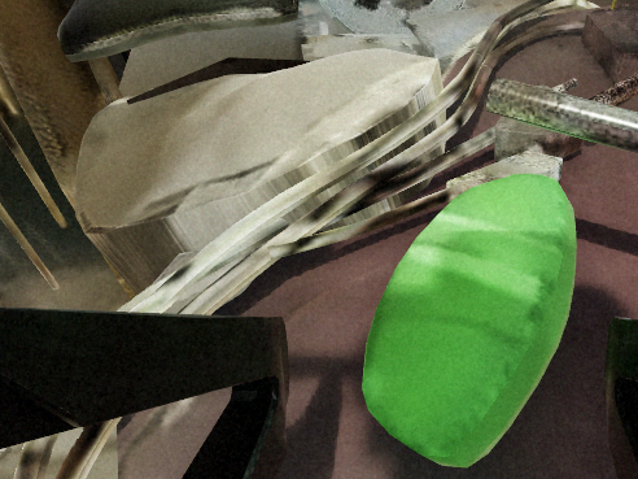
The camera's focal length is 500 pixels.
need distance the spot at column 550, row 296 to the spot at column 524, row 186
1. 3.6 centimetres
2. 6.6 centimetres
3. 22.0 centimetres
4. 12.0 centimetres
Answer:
1
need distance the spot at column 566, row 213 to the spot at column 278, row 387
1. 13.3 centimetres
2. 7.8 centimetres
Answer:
2
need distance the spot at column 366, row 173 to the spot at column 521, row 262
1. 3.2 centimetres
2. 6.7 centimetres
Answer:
2
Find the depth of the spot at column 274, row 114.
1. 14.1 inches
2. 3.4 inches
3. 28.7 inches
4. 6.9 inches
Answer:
4
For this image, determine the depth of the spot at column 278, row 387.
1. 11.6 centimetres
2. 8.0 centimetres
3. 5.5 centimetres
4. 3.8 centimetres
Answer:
2
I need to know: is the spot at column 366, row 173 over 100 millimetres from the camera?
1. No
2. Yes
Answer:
2
